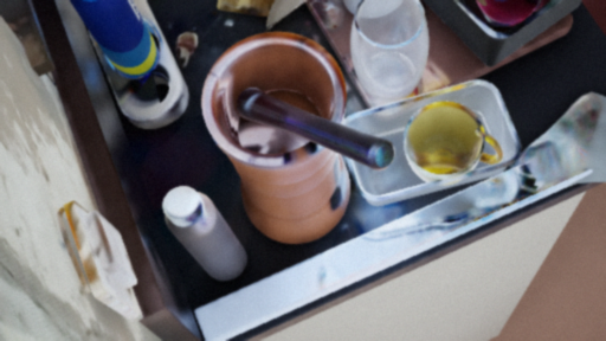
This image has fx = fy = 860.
| the spot at pixel (563, 298) distance from lens | 74.2 inches. |
| measured depth of the dark rod near (356, 149) | 26.8 inches. |
| range the spot at pixel (563, 298) to the dark rod near (356, 149) | 53.1 inches. |
| the yellow glass mug near (436, 134) camera depth | 37.5 inches. |
| the spot at pixel (314, 187) camera distance | 33.4 inches. |
| the spot at pixel (278, 45) distance from viewpoint | 31.7 inches. |
| the clear glass cup near (391, 71) z distance from camera | 34.6 inches. |
